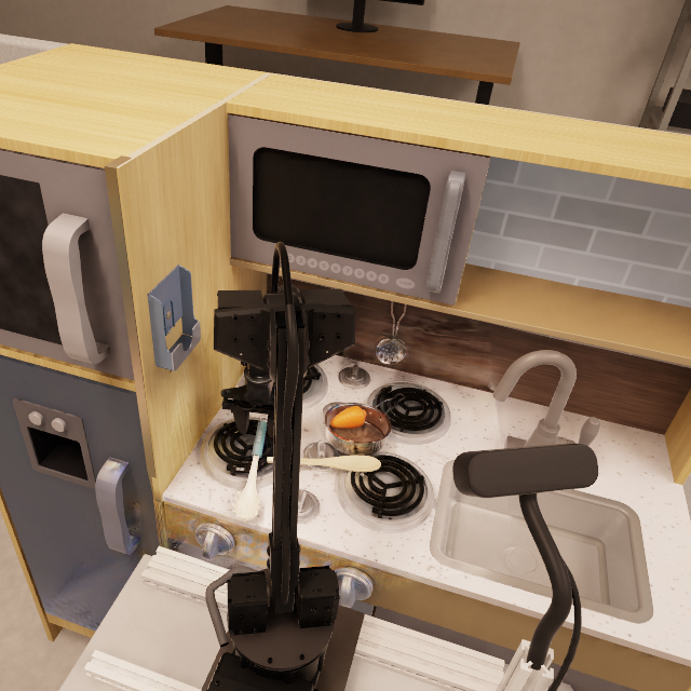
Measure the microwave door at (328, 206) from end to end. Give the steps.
Real size ~ 30.9 cm
Endpoints: (230, 190), (472, 230)
Size in the image = sqrt((472 - 230)**2 + (230 - 190)**2) = 245 px
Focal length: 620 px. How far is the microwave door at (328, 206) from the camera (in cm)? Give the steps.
Distance from the camera = focal length * real size / size in the image = 620 * 30.9 / 245 = 78.2 cm
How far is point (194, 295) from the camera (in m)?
0.775
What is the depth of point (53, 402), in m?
0.806
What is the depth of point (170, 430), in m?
0.797
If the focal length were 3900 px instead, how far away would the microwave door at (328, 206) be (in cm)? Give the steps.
Distance from the camera = focal length * real size / size in the image = 3900 * 30.9 / 245 = 491.9 cm
